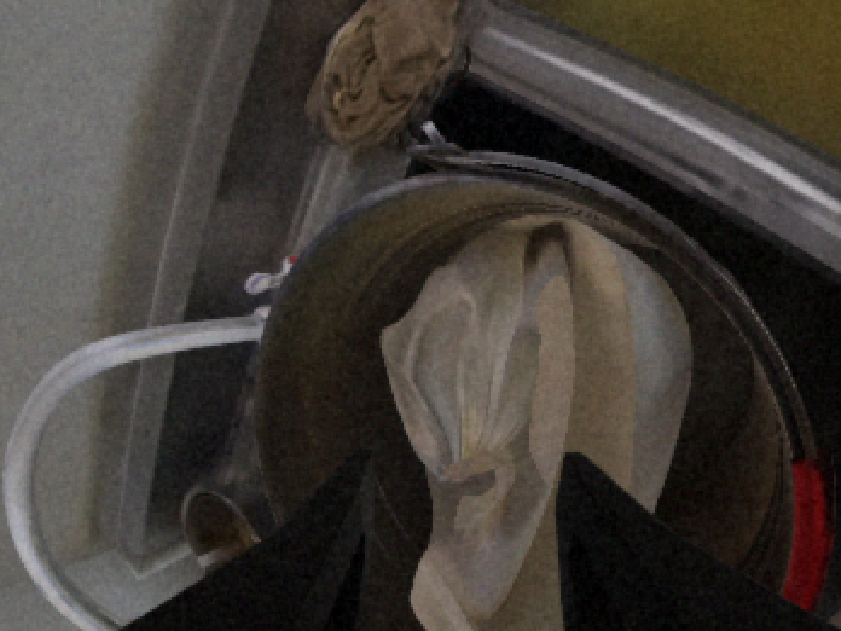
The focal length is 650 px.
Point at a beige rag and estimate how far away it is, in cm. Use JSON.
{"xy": [416, 37], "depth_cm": 40.7}
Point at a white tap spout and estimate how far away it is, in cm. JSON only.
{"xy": [18, 479], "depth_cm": 28.3}
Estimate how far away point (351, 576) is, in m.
0.093
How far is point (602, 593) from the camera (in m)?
0.089
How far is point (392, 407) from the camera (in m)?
0.461
